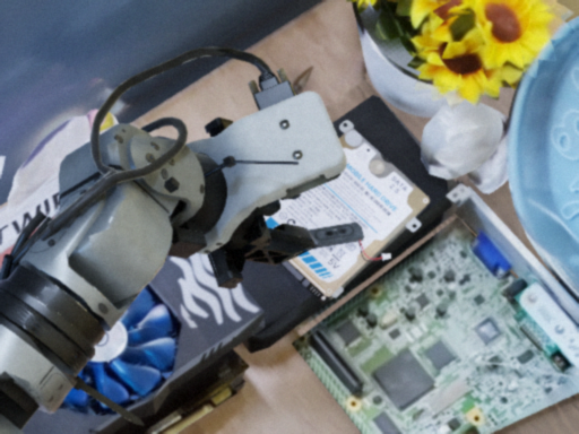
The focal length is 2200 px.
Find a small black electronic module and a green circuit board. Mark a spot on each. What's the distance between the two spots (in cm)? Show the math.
Small black electronic module: pixel (353, 229), depth ≈ 137.3 cm
Green circuit board: pixel (503, 354), depth ≈ 139.4 cm
Difference across the image ≈ 12.4 cm
Depth difference = 139.4 - 137.3 = 2.1 cm
Total distance = √(difference across the image² + depth difference²) = √(12.4² + 2.1²) = 12.6 cm
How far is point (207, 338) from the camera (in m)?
1.313
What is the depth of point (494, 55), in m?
1.328
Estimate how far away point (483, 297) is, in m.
1.409
